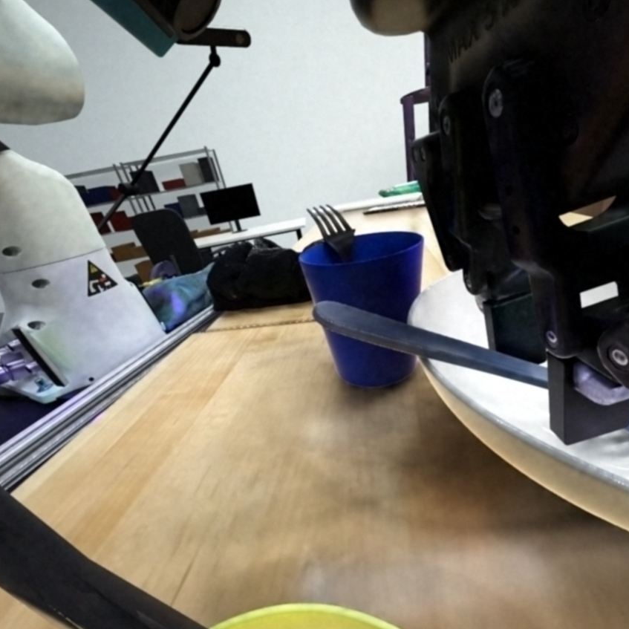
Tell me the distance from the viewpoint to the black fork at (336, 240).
about 0.228 metres
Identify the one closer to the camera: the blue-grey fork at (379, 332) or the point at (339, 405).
the blue-grey fork at (379, 332)
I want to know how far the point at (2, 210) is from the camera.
about 0.316 metres
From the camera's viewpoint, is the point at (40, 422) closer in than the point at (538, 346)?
no
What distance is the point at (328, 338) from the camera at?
about 0.206 metres
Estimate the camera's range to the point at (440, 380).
about 0.088 metres
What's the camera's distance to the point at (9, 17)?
about 0.320 metres
